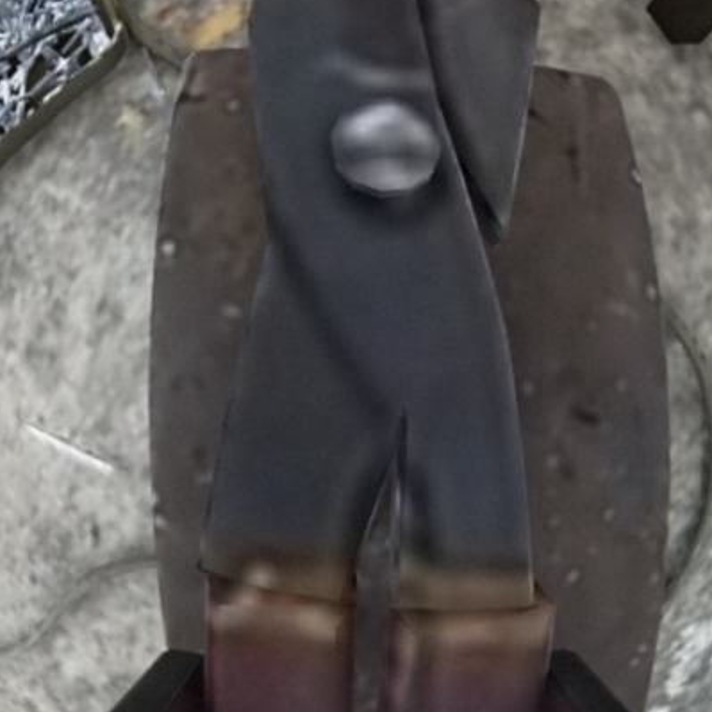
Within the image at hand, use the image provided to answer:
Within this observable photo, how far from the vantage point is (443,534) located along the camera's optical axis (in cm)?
4.7

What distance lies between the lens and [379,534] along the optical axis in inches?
4.04

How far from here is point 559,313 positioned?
10.3 cm

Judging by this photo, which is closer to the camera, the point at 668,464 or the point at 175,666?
the point at 175,666

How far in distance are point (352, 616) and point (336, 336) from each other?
2.8 centimetres

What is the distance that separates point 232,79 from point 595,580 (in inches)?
5.69

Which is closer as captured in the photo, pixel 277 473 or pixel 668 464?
pixel 277 473

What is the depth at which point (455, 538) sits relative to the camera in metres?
0.05

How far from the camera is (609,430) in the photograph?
102mm

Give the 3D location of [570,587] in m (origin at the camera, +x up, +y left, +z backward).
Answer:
(-0.054, -0.049, -0.102)

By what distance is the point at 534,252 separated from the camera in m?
0.10

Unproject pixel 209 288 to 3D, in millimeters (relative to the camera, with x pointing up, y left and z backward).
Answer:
(14, 31, -104)

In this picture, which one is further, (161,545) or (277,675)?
(161,545)

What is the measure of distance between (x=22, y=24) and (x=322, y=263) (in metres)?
0.20

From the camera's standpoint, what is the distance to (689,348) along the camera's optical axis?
14.2 centimetres

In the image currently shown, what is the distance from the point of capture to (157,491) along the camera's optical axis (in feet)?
0.34
